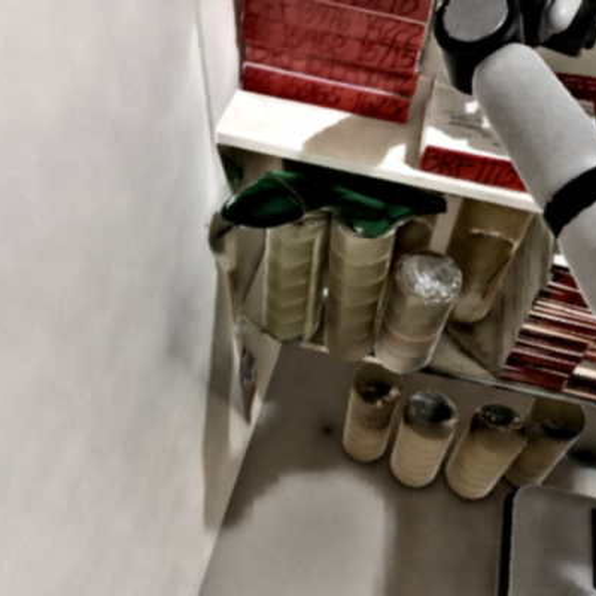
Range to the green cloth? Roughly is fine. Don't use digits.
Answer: eighty-two centimetres
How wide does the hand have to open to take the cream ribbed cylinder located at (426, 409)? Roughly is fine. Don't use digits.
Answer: ten centimetres
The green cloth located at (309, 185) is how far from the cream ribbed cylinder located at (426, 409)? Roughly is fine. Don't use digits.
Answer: sixty centimetres
